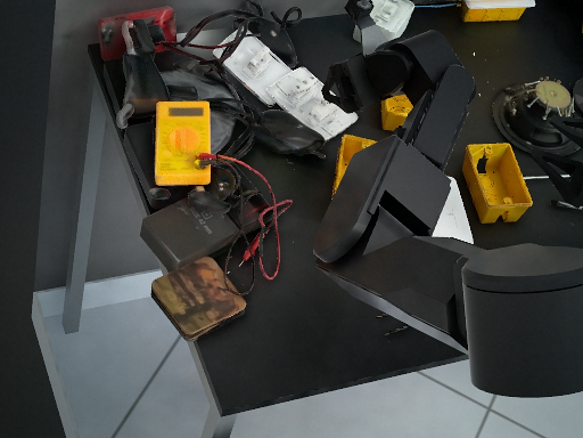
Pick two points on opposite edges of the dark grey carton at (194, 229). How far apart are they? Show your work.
Physical span ≈ 10.7 cm
Edge pixels: (151, 250), (226, 214)
Span in pixels = √((226 − 151)² + (250 − 214)²) = 83 px
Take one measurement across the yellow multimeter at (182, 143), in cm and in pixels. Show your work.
Physical span ≈ 7.0 cm
Edge pixels: (156, 143), (210, 143)
Span in pixels = 210 − 156 = 54 px
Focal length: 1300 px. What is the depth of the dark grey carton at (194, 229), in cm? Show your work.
Depth = focal length × physical span / span in pixels = 1300 × 10.7 / 83 = 167.6 cm
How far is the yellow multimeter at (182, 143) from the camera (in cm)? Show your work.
Depth = focal length × physical span / span in pixels = 1300 × 7.0 / 54 = 168.5 cm
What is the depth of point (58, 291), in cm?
237.0
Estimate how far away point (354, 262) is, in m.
1.40
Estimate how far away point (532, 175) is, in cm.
188.2
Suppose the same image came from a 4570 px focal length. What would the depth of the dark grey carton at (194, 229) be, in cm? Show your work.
Depth = focal length × physical span / span in pixels = 4570 × 10.7 / 83 = 589.1 cm
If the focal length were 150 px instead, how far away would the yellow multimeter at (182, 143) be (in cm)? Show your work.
Depth = focal length × physical span / span in pixels = 150 × 7.0 / 54 = 19.4 cm
